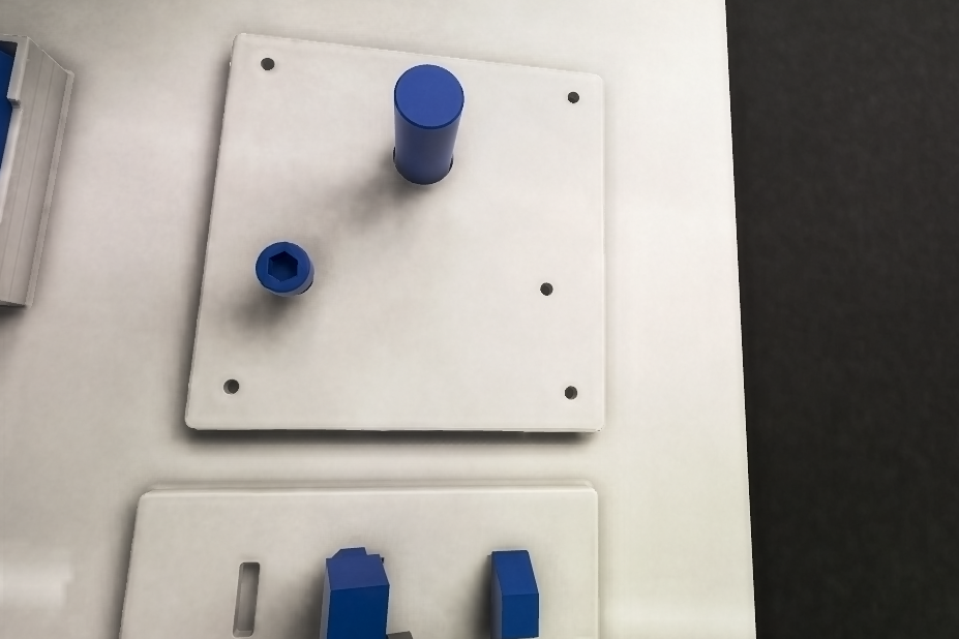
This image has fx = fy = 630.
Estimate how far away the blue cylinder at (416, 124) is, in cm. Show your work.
True size ≈ 1.6 cm
Edge pixels: (394, 124), (459, 124)
Apparent size = 459 − 394 = 65 px
Depth = focal length × true size ÷ apparent size = 630 × 1.6 ÷ 65 = 15.5 cm
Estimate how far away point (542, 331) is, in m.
0.179
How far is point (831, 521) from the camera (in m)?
0.200
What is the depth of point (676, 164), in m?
0.208
